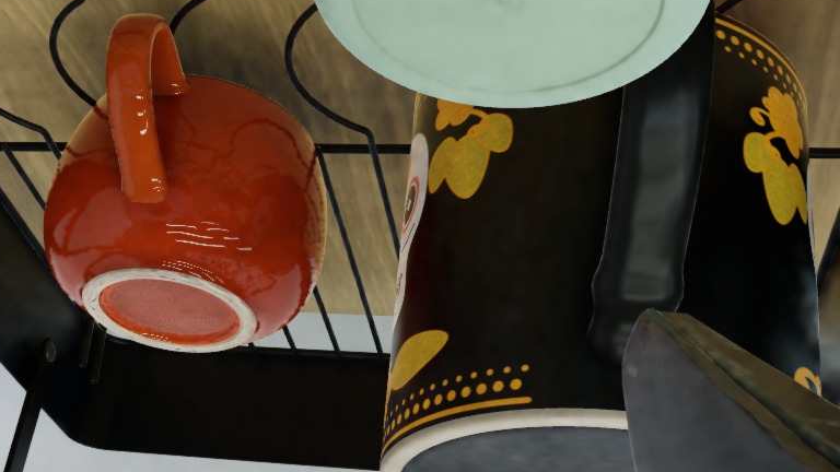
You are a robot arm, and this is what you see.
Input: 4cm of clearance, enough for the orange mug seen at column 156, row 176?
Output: No
